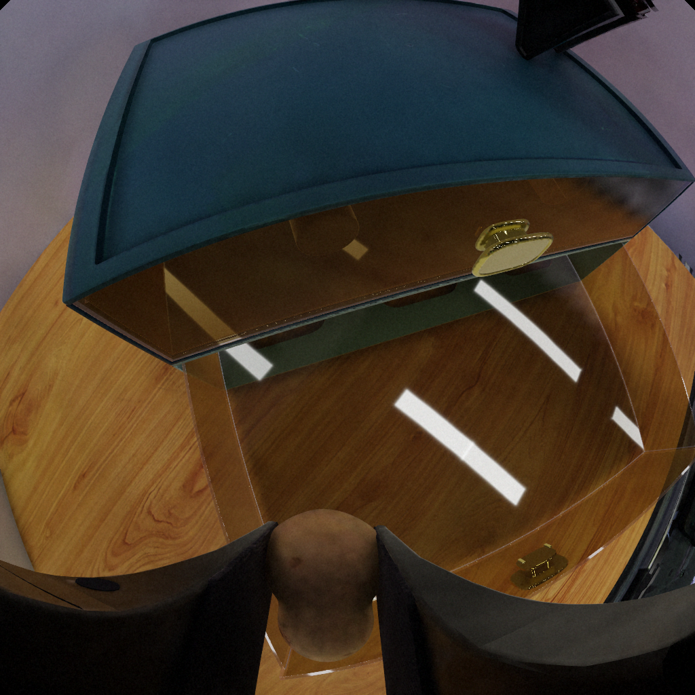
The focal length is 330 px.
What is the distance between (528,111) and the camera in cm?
11.0

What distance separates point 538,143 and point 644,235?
366 millimetres

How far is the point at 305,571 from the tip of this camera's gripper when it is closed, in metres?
0.03

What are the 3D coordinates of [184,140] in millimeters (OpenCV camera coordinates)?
(-61, -78, 99)

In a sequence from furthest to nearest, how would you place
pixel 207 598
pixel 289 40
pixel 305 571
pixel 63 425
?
pixel 63 425 > pixel 289 40 > pixel 305 571 > pixel 207 598

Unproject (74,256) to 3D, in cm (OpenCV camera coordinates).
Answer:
(-8.9, -3.0, 8.0)

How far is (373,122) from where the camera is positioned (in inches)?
3.97

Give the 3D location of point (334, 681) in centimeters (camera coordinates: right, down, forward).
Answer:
(-1.0, 26.0, 16.7)

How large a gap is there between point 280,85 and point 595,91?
0.665ft

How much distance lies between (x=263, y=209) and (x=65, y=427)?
0.29 meters

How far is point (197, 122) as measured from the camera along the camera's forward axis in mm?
102

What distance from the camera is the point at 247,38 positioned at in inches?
5.11

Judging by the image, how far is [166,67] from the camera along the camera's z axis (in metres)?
0.12

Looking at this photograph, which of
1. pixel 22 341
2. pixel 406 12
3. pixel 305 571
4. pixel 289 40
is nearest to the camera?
pixel 305 571

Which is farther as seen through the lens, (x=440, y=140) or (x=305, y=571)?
(x=440, y=140)

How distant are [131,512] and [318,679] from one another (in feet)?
0.65

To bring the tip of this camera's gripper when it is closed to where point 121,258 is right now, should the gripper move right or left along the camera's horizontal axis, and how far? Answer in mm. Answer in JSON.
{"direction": "left", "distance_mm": 58}

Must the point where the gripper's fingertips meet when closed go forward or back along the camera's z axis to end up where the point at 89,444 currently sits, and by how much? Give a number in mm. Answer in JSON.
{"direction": "forward", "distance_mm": 119}

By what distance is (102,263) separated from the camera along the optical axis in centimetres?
7.9

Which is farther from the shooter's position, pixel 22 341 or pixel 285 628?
pixel 22 341

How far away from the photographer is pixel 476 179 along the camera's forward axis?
0.292 feet

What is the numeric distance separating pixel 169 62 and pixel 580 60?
28.8 centimetres

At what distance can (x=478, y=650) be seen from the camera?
0.79 inches

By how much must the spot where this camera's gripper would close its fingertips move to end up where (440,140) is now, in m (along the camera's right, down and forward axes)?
(0.040, -0.128, 0.001)

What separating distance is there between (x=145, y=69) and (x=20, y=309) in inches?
12.29

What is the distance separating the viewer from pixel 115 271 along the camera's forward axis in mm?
78

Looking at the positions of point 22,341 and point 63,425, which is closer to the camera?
point 63,425
